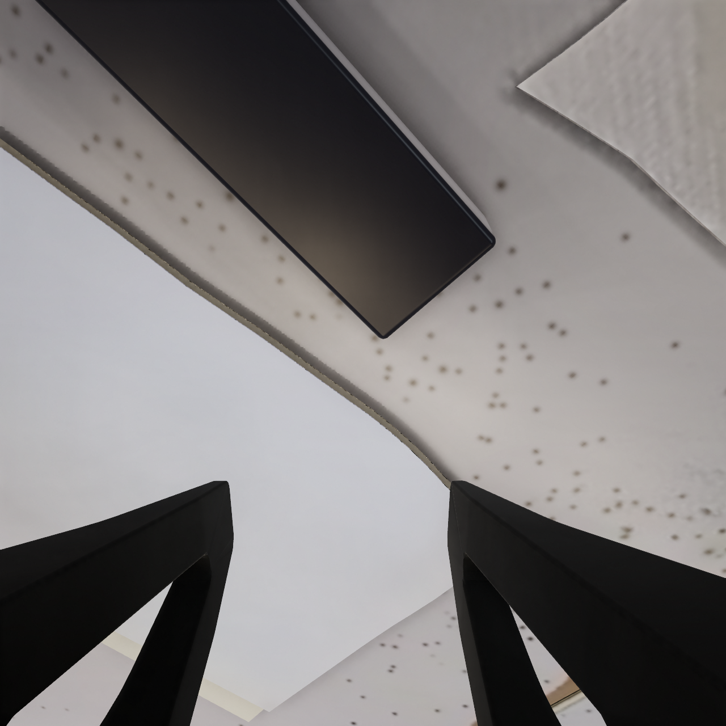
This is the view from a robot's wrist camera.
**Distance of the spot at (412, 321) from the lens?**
Approximately 147 millimetres

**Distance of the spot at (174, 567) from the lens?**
Approximately 71 millimetres

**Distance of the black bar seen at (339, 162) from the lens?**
Approximately 105 millimetres

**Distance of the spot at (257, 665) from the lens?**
Approximately 216 millimetres

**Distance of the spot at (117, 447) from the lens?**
Approximately 173 millimetres

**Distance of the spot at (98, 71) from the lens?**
Approximately 128 millimetres

